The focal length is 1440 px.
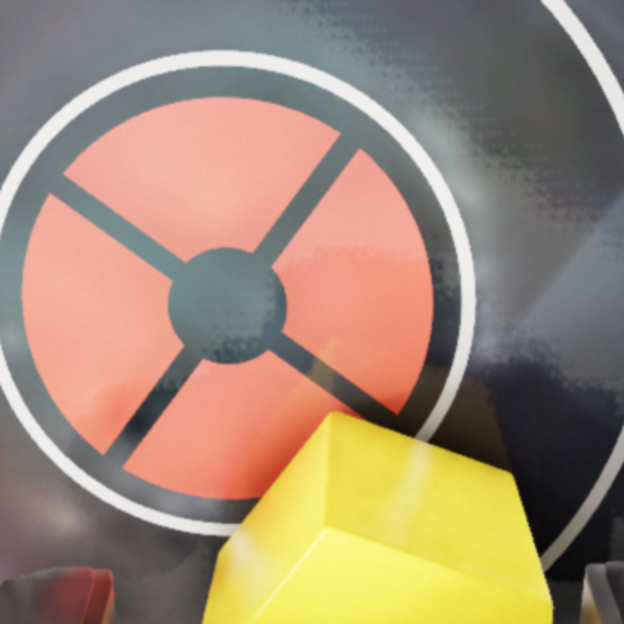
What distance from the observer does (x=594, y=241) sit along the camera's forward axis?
0.17m

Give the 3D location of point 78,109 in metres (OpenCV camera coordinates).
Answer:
(-0.028, -0.024, 0.173)

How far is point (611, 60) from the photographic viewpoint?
0.558ft

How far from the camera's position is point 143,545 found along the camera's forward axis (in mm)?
186

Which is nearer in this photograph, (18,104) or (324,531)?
(324,531)

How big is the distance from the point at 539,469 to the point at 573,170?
0.04m

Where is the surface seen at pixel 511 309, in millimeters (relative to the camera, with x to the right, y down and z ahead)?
(25, 0, 177)

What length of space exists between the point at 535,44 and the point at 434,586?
0.07 metres

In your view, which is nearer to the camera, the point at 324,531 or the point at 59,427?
the point at 324,531

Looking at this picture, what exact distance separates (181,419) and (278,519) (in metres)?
0.02

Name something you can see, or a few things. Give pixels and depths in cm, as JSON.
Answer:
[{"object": "yellow block", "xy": [366, 577], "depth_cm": 14.3}]

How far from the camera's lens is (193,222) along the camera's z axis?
0.18 metres

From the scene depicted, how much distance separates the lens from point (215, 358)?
0.590 feet

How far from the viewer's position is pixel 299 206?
0.574ft

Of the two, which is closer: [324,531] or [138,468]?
[324,531]

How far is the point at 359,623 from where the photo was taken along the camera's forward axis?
14.4cm

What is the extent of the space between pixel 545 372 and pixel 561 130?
0.03 m

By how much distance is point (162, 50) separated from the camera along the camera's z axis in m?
0.17
